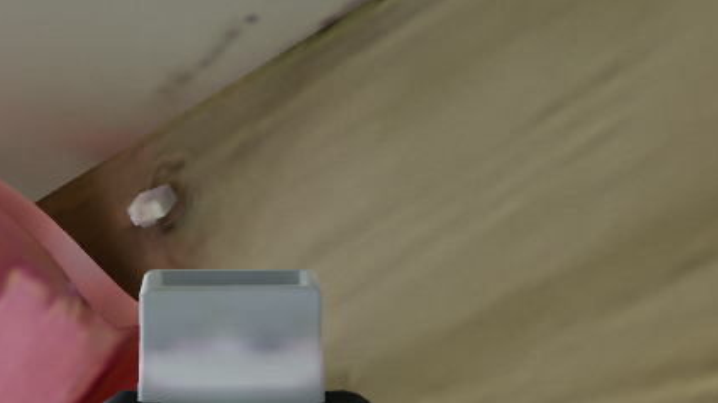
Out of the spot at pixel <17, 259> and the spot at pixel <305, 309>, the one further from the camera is the spot at pixel <17, 259>.
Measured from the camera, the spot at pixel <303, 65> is 16.7 in away.
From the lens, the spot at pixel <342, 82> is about 16.3 in away.
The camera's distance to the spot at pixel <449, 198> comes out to 14.9 in.
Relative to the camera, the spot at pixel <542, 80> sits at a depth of 14.8 in.
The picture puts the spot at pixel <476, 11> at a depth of 15.6 in.
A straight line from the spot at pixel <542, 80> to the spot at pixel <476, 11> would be 1.1 in long.
